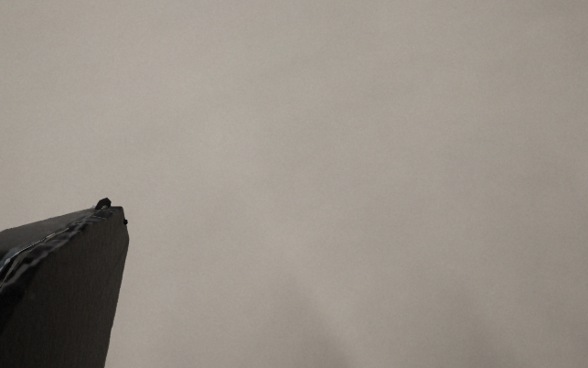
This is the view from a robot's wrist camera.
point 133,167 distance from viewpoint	19.2 cm
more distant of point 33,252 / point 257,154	point 257,154
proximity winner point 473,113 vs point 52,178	point 473,113
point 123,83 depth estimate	20.8 cm
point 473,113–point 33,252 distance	12.0 cm
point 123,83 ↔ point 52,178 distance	3.5 cm
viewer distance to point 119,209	10.5 cm
